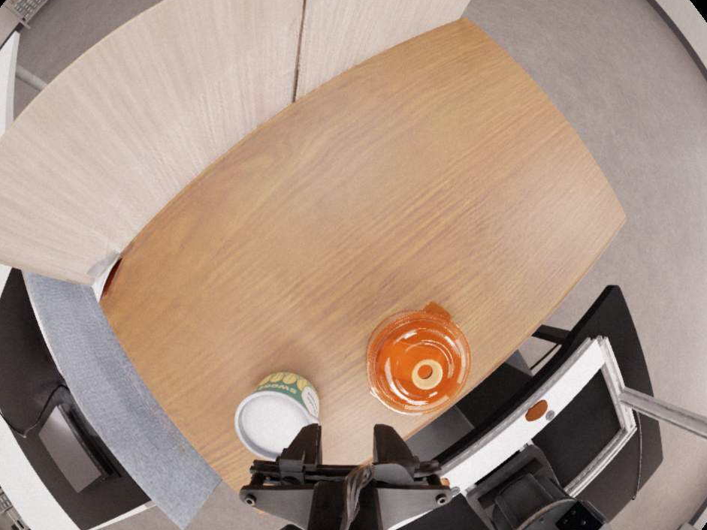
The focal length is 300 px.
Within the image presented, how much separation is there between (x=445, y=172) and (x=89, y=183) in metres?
0.317

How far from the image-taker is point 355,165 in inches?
10.94

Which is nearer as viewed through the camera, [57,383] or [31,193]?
[31,193]

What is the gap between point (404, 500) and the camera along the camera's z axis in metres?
0.109

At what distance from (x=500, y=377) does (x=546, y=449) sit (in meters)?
0.338

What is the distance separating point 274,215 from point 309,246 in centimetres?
4.6

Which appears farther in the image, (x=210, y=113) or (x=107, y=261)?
(x=107, y=261)

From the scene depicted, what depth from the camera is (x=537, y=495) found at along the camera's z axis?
208 mm

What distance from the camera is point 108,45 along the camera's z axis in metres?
0.095

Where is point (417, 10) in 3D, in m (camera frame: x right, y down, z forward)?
(0.070, -0.275, 0.240)

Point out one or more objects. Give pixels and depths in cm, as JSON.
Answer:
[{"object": "orange transparent lid", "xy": [425, 365], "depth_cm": 21.6}, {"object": "dark grey box", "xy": [77, 448], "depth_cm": 22.5}, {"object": "corn can", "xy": [300, 386], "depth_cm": 24.3}]

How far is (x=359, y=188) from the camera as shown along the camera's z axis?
27.7 centimetres

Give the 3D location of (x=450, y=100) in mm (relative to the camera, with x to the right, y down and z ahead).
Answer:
(106, -179, 283)

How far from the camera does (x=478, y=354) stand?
0.887ft

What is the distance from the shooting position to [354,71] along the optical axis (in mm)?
284

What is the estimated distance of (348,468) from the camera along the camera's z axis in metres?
0.134

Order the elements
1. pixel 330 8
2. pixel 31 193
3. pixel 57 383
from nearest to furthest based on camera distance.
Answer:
pixel 31 193 < pixel 330 8 < pixel 57 383

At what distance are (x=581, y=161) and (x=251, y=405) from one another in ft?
1.454
